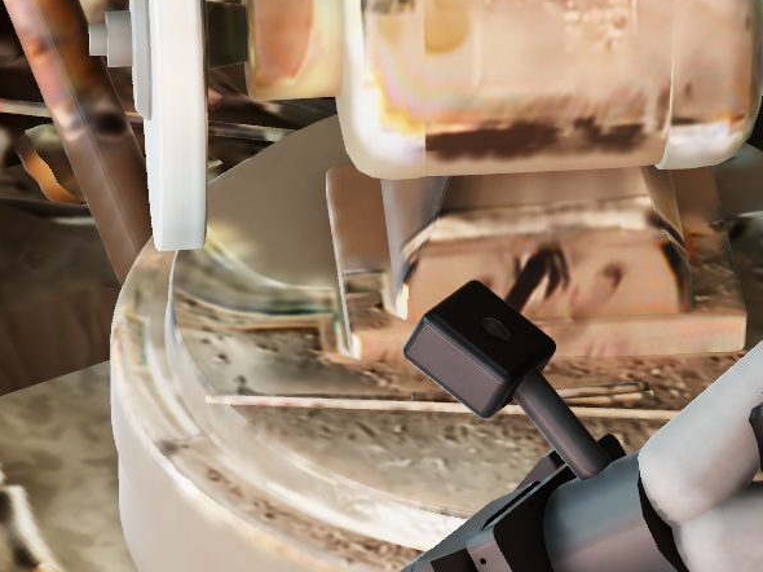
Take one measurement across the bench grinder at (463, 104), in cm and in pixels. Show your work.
Physical span ≈ 29.7 cm
Opposite edges: (133, 84), (755, 122)
Span in pixels = √((755 - 133)² + (122 - 84)²) = 623 px
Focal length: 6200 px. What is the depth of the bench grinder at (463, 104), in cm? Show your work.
Depth = focal length · physical span / span in pixels = 6200 · 29.7 / 623 = 295.6 cm
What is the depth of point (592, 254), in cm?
301.1
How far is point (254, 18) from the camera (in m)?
2.966
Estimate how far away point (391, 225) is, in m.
3.071
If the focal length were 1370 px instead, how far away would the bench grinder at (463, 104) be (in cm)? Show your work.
Depth = focal length · physical span / span in pixels = 1370 · 29.7 / 623 = 65.3 cm
